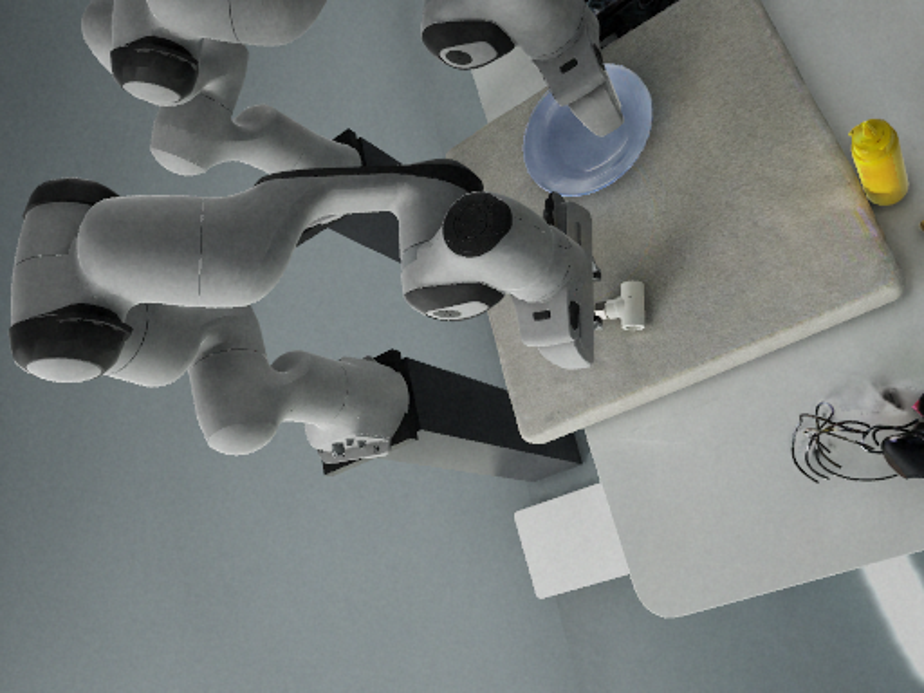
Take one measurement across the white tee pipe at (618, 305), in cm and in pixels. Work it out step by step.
Physical span ≈ 6.5 cm
Endpoints: (595, 305), (644, 305)
Span in the image = 644 − 595 = 49 px
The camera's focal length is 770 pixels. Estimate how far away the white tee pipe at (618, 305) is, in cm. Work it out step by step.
Depth = focal length × physical span ÷ span in the image = 770 × 6.5 ÷ 49 = 102.1 cm
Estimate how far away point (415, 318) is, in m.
2.252
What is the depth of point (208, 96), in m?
1.261
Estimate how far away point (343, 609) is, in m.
2.171
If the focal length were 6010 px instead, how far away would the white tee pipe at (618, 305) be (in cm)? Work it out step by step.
Depth = focal length × physical span ÷ span in the image = 6010 × 6.5 ÷ 49 = 797.2 cm
